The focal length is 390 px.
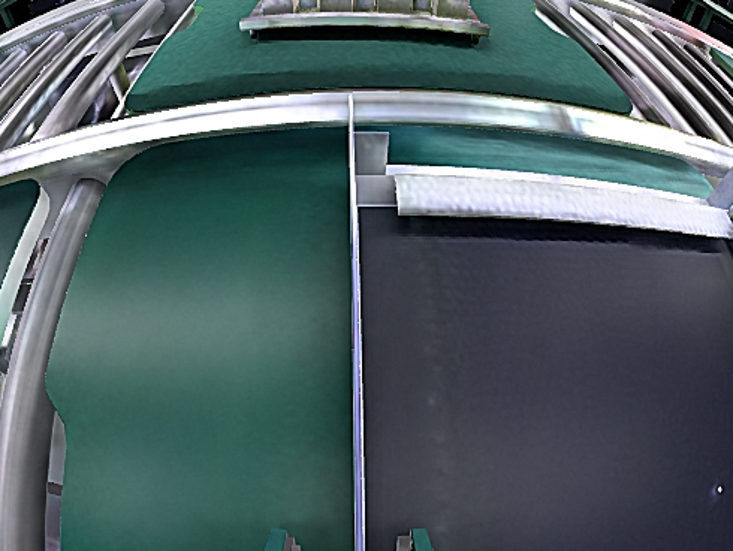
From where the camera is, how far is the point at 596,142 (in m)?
0.27

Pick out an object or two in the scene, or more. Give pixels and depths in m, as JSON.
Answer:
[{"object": "steel roller", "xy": [654, 87], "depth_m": 0.426}]

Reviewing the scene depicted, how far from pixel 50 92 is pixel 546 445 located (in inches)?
26.50

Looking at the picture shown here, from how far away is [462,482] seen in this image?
0.404 feet

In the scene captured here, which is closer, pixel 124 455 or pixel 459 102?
pixel 124 455

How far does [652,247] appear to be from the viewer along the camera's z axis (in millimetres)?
186

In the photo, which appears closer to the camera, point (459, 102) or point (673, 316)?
point (673, 316)

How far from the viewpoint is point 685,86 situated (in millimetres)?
452

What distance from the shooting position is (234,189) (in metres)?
0.22

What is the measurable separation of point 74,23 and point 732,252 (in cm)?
99.6

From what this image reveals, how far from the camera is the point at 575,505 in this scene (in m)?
0.12

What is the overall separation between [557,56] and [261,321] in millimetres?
404

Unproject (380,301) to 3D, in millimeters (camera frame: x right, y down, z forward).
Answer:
(6, 11, 161)

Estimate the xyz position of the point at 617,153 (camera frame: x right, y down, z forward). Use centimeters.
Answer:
(20.0, -9.9, 26.1)

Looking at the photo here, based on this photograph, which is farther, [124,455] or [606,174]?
[606,174]

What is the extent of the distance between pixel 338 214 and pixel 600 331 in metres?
0.14

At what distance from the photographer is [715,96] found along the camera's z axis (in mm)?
471

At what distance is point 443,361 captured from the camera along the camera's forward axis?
0.15 m
